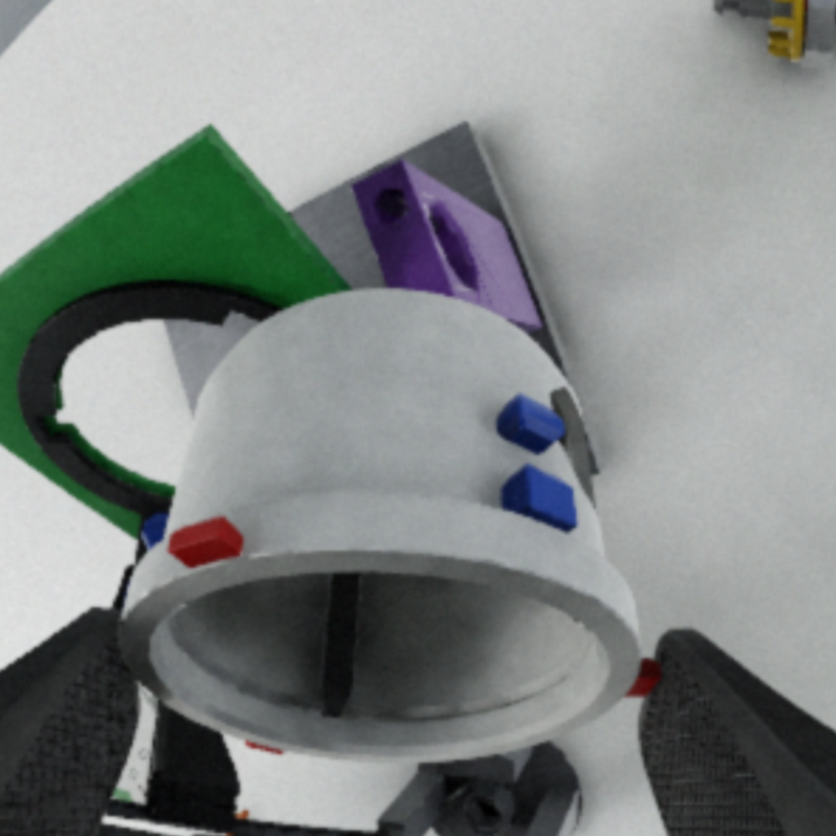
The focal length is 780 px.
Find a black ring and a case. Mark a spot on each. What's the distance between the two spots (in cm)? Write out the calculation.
Black ring: pixel (49, 348), depth ≈ 17.5 cm
Case: pixel (402, 484), depth ≈ 9.5 cm
Difference across the image ≈ 8.4 cm
Depth difference = 17.5 - 9.5 = 8.0 cm
Distance = √(difference across the image² + depth difference²) = √(8.4² + 8.0²) = 11.6 cm
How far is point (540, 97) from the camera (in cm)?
24.8
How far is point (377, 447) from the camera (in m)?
0.098
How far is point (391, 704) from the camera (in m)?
0.146
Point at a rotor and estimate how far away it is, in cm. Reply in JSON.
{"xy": [803, 4], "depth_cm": 17.8}
